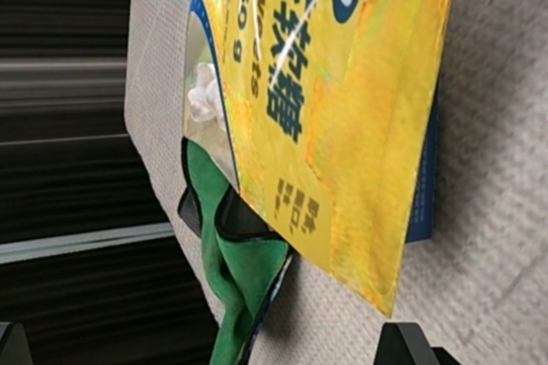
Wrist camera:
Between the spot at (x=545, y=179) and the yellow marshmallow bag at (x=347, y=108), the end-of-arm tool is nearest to the yellow marshmallow bag.
